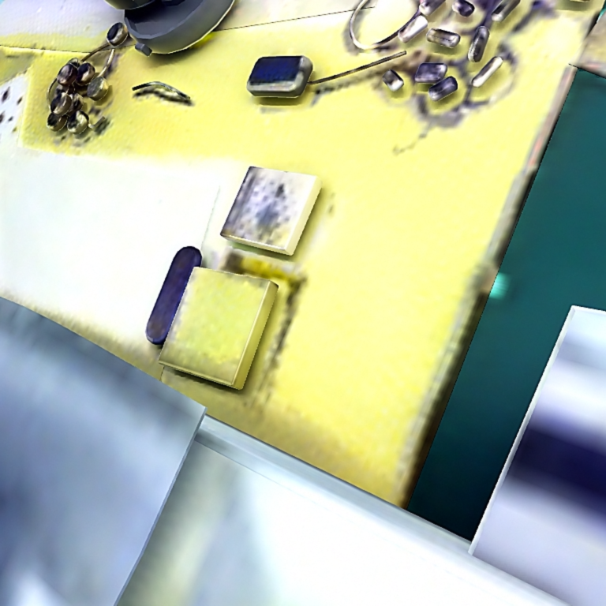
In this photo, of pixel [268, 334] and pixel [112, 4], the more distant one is pixel [112, 4].
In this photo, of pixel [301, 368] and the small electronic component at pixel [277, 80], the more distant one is the small electronic component at pixel [277, 80].
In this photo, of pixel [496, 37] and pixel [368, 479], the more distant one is pixel [496, 37].
